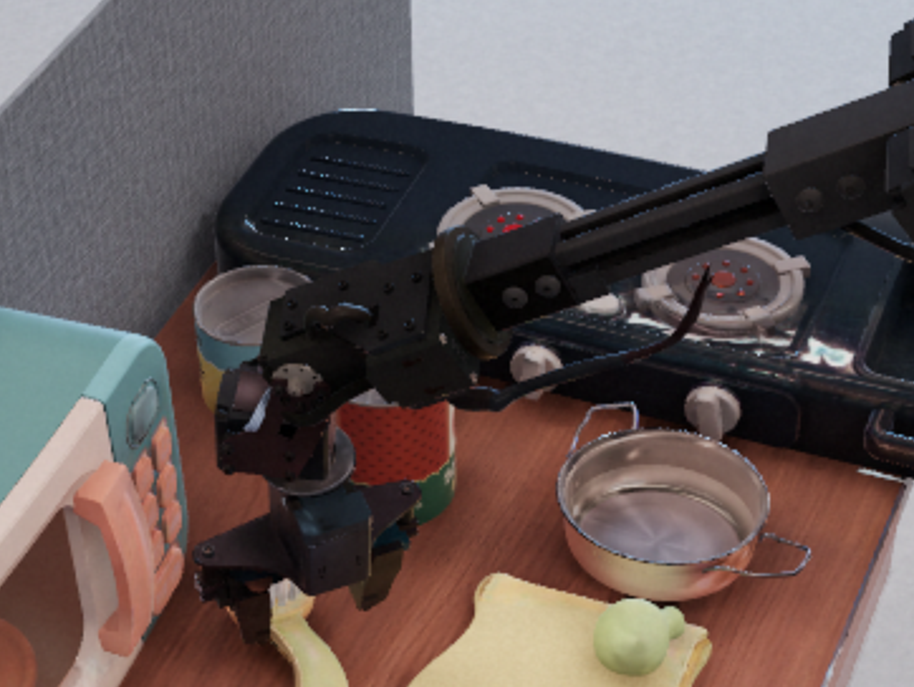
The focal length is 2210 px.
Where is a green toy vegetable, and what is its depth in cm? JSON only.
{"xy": [619, 640], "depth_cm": 96.3}
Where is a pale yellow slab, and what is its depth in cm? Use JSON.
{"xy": [534, 647], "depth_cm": 99.6}
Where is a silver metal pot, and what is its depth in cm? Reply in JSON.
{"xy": [640, 521], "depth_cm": 106.1}
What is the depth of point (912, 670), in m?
1.917
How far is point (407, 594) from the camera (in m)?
1.042
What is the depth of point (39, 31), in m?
2.861
